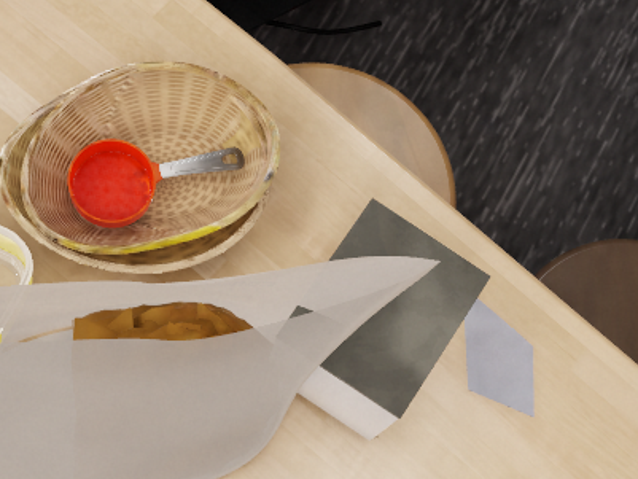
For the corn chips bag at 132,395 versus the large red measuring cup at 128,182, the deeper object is the large red measuring cup.
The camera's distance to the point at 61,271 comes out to 1076mm.
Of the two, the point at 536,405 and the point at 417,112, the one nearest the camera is the point at 536,405.
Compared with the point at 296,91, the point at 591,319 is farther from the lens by 306mm.
